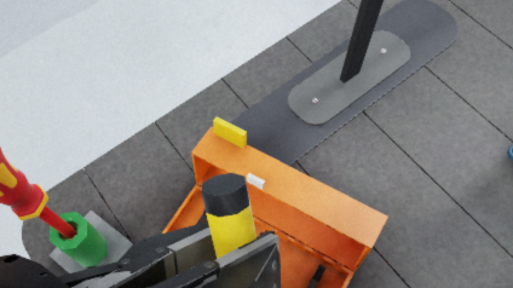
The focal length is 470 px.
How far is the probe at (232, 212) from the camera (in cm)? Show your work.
Actual size ≈ 1.8 cm
Opposite edges: (208, 219), (251, 208)
Apparent size = √((251 - 208)² + (219 - 208)²) = 44 px
Depth = focal length × actual size / apparent size = 470 × 1.8 / 44 = 19.2 cm
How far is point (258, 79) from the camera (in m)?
0.482
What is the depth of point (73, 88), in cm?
134.6
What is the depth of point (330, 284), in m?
0.388
